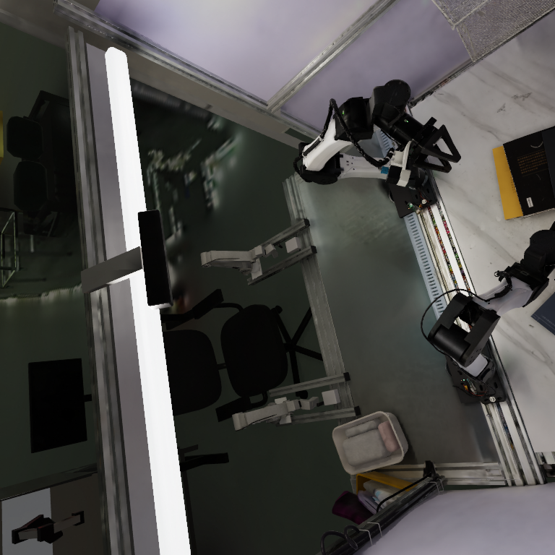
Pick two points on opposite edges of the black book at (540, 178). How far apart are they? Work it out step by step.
Physical size ≈ 21.4 cm
Edge pixels: (528, 134), (550, 210)
Size in the image = √((550 - 528)² + (210 - 134)²) = 79 px
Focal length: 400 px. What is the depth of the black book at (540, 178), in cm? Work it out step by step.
Distance = focal length · physical size / size in the image = 400 · 21.4 / 79 = 108.4 cm
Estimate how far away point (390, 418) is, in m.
1.263
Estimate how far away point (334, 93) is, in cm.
128.3
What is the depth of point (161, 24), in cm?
93.4
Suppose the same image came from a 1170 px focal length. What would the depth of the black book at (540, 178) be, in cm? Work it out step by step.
Distance = focal length · physical size / size in the image = 1170 · 21.4 / 79 = 316.9 cm
